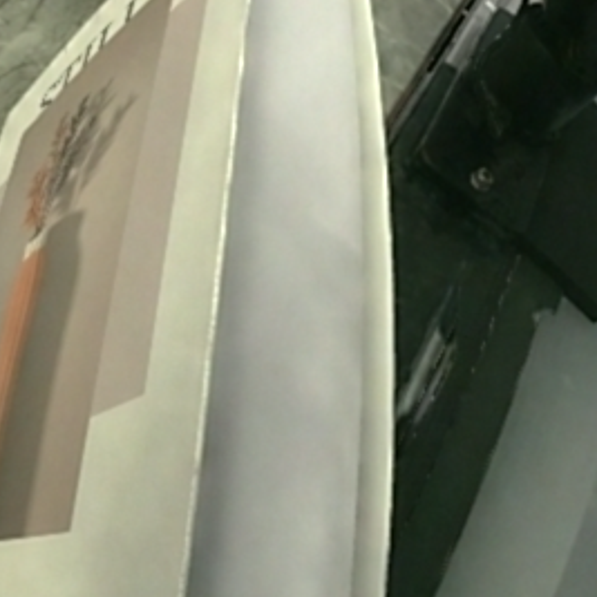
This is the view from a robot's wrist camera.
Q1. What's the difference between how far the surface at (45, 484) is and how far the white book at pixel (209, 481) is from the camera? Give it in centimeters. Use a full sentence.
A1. With the white book at pixel (209, 481) set to zero depth, the surface at (45, 484) sits at 2.0 centimeters.

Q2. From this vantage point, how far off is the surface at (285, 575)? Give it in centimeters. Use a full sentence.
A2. In this image, the depth of the surface at (285, 575) is roughly 9.8 centimeters.

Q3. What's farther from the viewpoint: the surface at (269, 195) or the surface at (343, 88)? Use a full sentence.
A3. Of the surface at (269, 195) and the surface at (343, 88), the one farther from the camera is the surface at (343, 88).

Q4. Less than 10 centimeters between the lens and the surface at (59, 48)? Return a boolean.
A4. false

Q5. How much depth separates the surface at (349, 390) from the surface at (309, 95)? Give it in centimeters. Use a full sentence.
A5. The difference in camera distance, the surface at (309, 95) minus the surface at (349, 390), is 2.5 centimeters.

